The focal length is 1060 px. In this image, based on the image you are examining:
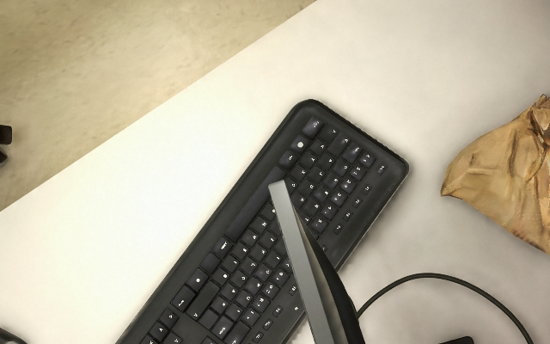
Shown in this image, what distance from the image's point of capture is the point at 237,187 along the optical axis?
1.263 meters

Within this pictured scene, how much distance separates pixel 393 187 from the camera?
1241 mm

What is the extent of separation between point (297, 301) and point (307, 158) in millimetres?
169

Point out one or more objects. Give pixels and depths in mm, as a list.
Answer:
- black computer monitor (329, 301): 758 mm

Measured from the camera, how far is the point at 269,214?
1.248 m

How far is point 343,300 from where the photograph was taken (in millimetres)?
837

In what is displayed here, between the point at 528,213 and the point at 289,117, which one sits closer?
the point at 528,213

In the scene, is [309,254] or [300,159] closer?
[309,254]

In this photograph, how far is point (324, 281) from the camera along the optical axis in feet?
2.534

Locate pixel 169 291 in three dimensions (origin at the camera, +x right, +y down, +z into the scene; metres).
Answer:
(-0.124, 0.140, 1.247)

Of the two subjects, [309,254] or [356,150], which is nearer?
[309,254]

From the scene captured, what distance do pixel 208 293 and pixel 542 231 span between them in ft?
1.282

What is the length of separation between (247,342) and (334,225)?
16.9 centimetres

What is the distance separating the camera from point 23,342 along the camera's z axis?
1253mm

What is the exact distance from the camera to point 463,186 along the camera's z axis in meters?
1.221

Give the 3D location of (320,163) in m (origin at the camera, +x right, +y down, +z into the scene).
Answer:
(0.053, -0.010, 1.253)

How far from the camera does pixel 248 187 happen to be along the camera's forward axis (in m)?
1.259

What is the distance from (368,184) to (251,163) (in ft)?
0.467
